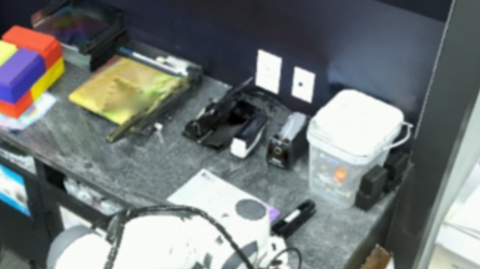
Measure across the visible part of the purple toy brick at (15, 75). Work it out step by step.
True size ≈ 11.9 cm
Opposite edges: (3, 63), (29, 89)
Size in the image = √((29 - 3)² + (89 - 63)²) = 37 px
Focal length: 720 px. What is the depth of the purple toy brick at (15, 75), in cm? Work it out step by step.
Distance = focal length · true size / size in the image = 720 · 11.9 / 37 = 231.6 cm
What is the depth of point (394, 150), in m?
2.19
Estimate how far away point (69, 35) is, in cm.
257.6
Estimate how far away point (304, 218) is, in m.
2.03
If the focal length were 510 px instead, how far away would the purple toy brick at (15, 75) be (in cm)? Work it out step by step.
Distance = focal length · true size / size in the image = 510 · 11.9 / 37 = 164.0 cm
